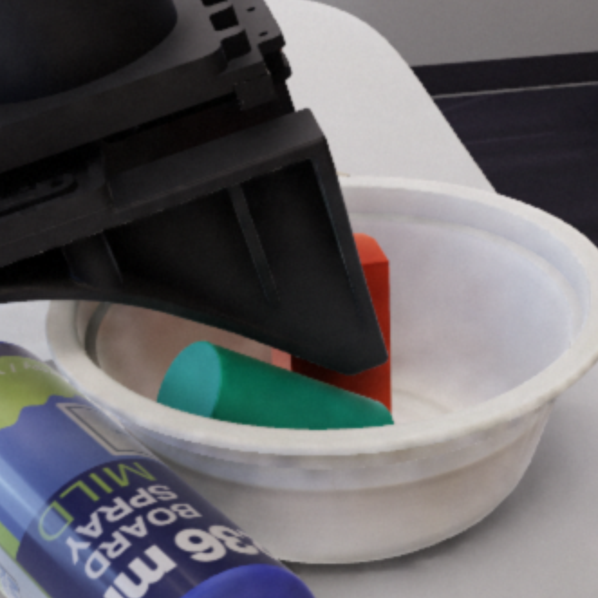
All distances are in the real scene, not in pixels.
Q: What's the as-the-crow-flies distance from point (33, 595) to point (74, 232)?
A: 85 mm
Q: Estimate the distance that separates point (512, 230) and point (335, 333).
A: 81 mm
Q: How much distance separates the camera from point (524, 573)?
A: 411 mm
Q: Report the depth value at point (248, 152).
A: 372 mm
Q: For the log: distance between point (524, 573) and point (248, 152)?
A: 134 mm
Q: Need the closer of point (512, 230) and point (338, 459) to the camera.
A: point (338, 459)
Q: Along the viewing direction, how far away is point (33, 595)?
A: 367 mm
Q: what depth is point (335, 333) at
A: 414 mm
